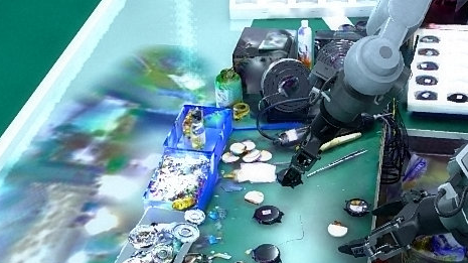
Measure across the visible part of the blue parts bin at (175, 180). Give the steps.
Physical size ≈ 11.9 cm
Edges: (151, 179), (215, 183)
Apparent size = √((215 − 151)² + (183 − 179)²) = 64 px
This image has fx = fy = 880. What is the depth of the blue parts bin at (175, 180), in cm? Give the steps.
Depth = focal length × physical size / apparent size = 880 × 11.9 / 64 = 163.6 cm
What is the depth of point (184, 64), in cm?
202.2
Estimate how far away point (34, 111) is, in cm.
183.1
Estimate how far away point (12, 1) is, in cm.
230.6
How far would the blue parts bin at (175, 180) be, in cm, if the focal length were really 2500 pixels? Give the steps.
Depth = focal length × physical size / apparent size = 2500 × 11.9 / 64 = 464.8 cm
